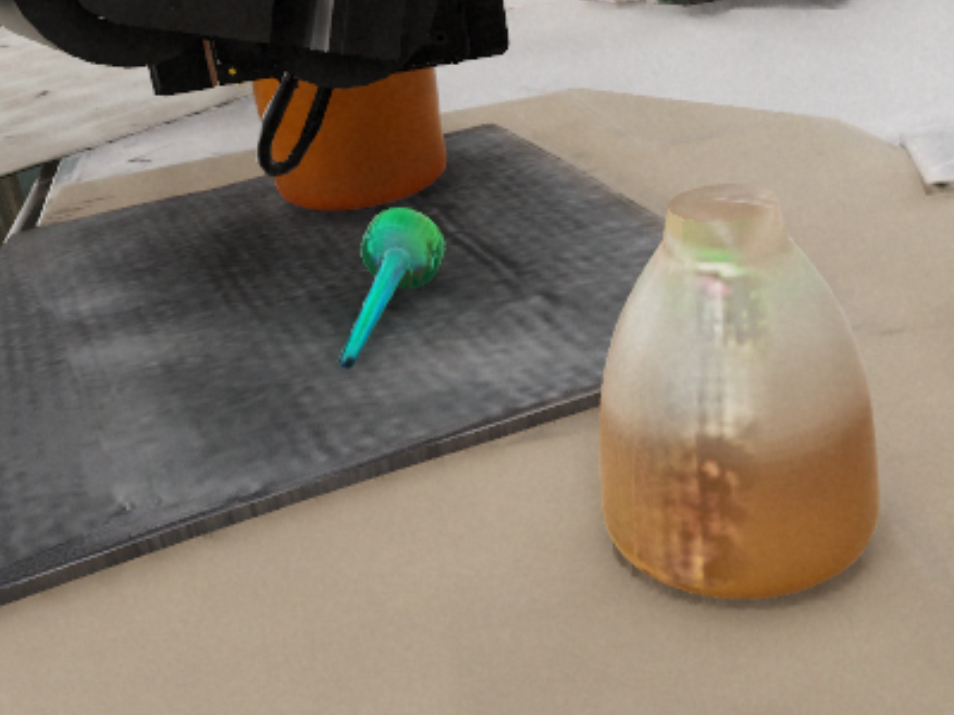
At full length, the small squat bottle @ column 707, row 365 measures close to 9.4 centimeters.
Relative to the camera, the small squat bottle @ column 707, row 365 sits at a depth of 23.5 centimeters.
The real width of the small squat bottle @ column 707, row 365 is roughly 6.1 centimeters.
